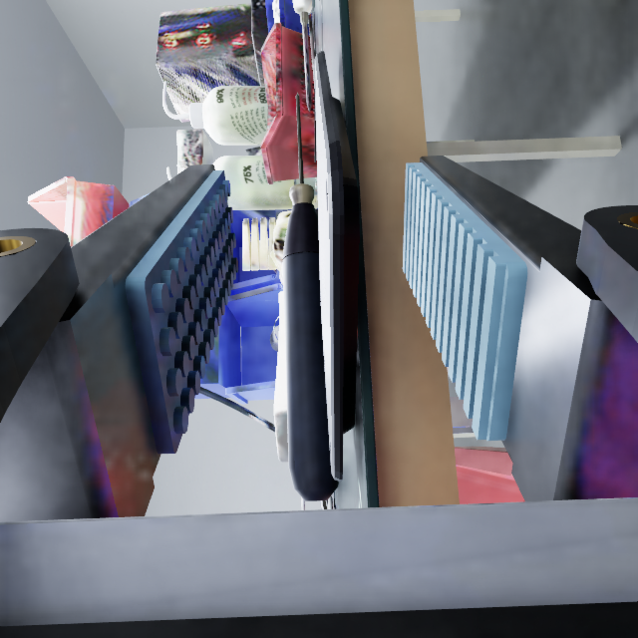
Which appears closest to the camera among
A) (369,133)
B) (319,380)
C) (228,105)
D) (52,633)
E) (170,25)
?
(52,633)

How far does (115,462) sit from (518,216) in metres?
0.053

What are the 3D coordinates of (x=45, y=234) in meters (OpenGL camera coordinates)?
(-0.024, 0.007, -0.048)

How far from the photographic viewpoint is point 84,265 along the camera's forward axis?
58mm

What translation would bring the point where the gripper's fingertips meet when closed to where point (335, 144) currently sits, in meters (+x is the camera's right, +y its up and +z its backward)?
(0.003, 0.017, -0.003)

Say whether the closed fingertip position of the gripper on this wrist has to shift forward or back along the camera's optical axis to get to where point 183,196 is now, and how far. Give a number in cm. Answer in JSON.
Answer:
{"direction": "back", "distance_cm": 2.8}

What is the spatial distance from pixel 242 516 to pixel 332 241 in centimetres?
9.5

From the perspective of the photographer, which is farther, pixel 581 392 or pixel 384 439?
pixel 384 439

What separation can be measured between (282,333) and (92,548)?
19.57 inches

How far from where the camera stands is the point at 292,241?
1.331 ft

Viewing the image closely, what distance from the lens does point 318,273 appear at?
1.309 ft

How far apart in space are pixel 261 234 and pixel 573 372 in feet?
2.222

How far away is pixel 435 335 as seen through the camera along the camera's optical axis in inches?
3.49

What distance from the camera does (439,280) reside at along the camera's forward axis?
0.278ft

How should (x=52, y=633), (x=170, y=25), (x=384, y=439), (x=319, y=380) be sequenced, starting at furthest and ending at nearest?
(x=170, y=25)
(x=319, y=380)
(x=384, y=439)
(x=52, y=633)

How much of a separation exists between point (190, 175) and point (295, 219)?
316 mm

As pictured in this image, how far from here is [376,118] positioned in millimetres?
175

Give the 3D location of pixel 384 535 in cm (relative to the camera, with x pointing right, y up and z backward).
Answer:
(0.3, -0.9, -2.4)

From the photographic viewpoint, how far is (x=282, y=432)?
0.458m

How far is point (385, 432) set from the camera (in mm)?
154

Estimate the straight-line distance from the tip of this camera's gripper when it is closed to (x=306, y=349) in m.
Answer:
0.274

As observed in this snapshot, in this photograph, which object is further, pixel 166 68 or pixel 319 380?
pixel 166 68

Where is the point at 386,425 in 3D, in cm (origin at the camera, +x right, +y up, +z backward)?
(1.8, -2.9, -15.4)

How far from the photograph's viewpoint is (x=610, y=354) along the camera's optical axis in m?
0.045

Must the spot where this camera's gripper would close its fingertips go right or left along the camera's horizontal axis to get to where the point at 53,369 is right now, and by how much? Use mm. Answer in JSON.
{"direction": "left", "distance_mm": 21}

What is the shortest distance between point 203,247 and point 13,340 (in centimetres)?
5.5

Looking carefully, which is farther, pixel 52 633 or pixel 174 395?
pixel 174 395
